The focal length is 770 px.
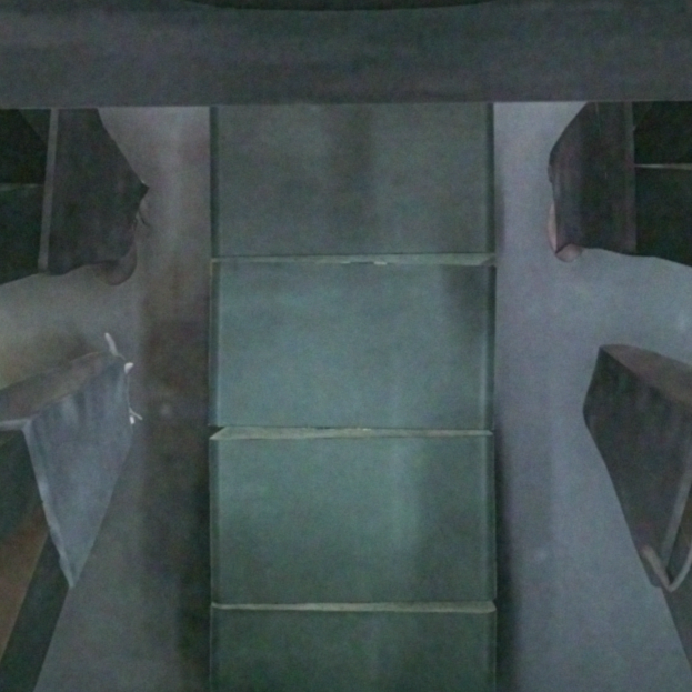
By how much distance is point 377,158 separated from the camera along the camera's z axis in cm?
9.7

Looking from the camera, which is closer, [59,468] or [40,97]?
[40,97]

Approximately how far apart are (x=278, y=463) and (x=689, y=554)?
48 mm

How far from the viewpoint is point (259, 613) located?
9.8 centimetres

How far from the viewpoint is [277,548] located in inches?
3.84

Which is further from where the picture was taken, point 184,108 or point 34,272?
point 184,108

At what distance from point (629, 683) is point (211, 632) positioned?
0.079m

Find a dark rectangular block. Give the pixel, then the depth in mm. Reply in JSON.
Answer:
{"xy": [364, 370], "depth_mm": 98}

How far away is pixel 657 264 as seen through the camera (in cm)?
13.4

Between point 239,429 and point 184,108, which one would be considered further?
point 184,108

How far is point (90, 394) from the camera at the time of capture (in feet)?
0.305

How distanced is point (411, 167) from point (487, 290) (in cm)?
1.8

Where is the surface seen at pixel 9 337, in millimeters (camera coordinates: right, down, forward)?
(-59, -2, 135)

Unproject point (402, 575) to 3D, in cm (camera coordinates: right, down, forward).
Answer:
(0.7, 2.9, 9.8)

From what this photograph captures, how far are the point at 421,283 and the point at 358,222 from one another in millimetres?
11

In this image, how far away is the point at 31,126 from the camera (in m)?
0.088

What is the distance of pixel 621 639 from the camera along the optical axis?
134 mm

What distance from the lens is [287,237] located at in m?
0.098
